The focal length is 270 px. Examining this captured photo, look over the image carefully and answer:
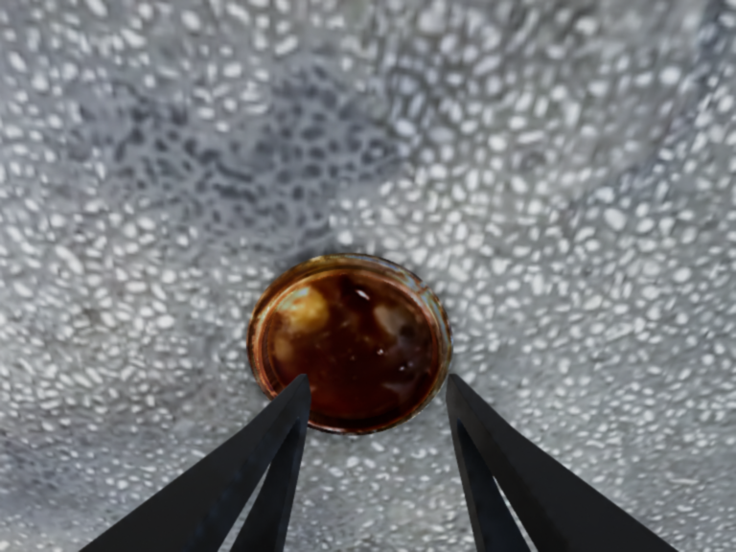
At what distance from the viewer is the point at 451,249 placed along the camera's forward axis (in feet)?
0.416

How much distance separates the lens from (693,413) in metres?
0.153

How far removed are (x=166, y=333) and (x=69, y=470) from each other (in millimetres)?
123

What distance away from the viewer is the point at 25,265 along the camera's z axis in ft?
0.426

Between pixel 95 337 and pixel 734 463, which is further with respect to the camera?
pixel 734 463

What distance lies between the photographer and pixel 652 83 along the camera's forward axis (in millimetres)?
107

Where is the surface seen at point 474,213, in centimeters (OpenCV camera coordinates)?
(4.9, -2.9, 12.2)

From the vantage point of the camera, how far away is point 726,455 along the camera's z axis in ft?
0.531

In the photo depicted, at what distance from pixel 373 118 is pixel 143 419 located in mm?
205

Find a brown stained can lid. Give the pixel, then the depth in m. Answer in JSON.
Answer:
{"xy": [340, 340], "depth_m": 0.138}

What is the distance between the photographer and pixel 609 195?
119mm

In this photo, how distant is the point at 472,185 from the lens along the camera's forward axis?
119 millimetres

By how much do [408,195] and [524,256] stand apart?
0.207 ft

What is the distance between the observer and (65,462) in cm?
16.3

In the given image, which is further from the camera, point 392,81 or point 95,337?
point 95,337

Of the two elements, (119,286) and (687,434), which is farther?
(687,434)

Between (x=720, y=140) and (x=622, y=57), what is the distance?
57 mm

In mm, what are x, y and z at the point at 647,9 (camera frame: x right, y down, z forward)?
(106, -101, 101)
